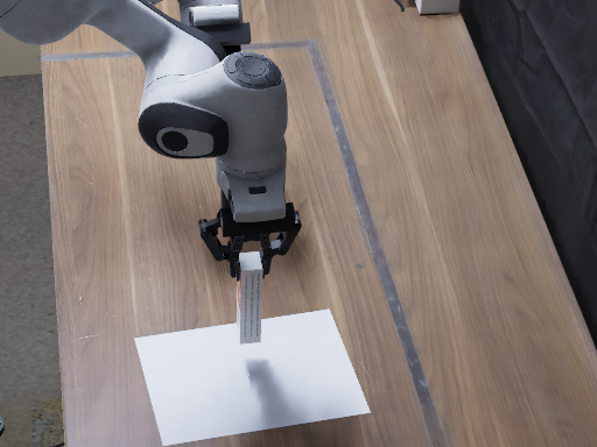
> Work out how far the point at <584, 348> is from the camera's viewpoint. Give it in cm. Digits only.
259
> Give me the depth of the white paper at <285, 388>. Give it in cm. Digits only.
252
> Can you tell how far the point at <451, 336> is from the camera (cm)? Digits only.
261
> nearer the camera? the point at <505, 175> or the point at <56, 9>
point at <56, 9>
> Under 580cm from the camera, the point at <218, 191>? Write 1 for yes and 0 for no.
1
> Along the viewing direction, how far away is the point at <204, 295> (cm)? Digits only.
268
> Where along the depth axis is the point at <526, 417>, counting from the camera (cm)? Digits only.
248
